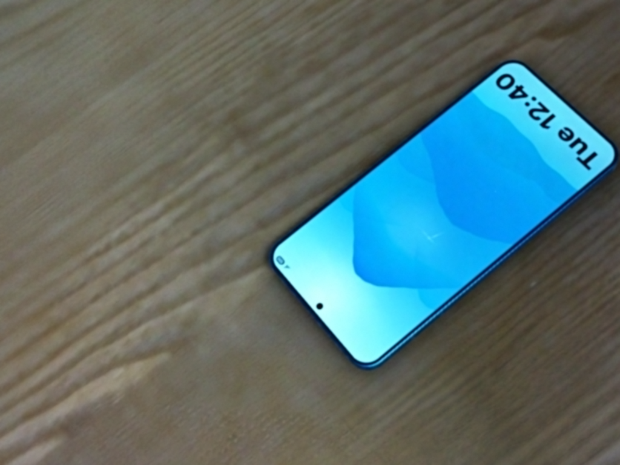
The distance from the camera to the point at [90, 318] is 43 cm.
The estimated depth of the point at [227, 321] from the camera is 42 cm.
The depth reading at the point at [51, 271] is 45 cm.
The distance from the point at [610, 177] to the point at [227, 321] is 19 cm.
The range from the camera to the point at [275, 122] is 46 cm.
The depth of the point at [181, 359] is 42 cm.
